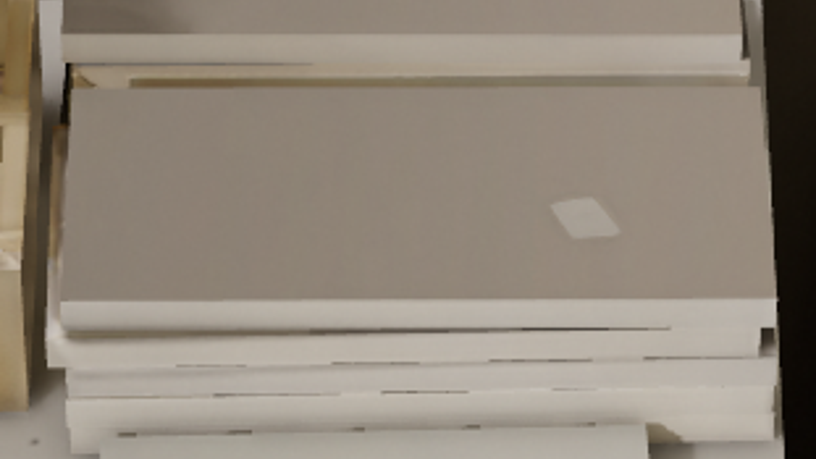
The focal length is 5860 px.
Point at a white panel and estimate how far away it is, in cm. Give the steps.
Location: (376, 402)
Endpoints: (66, 406), (774, 406)
Size in pixels = 774 − 66 = 708 px
True size ≈ 32.3 cm
Depth = focal length × true size ÷ size in pixels = 5860 × 32.3 ÷ 708 = 267.3 cm
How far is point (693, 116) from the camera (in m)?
2.748
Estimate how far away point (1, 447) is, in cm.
268.5
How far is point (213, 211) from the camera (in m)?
2.680
